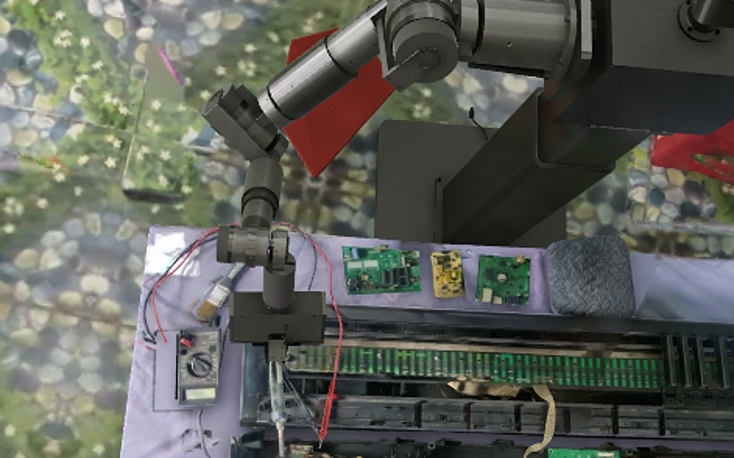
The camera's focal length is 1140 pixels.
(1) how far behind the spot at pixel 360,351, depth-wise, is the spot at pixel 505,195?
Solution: approximately 0.33 m
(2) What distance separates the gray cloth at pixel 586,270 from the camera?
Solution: approximately 2.14 m
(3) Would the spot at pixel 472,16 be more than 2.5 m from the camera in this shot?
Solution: no
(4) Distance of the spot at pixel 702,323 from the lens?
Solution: approximately 2.15 m
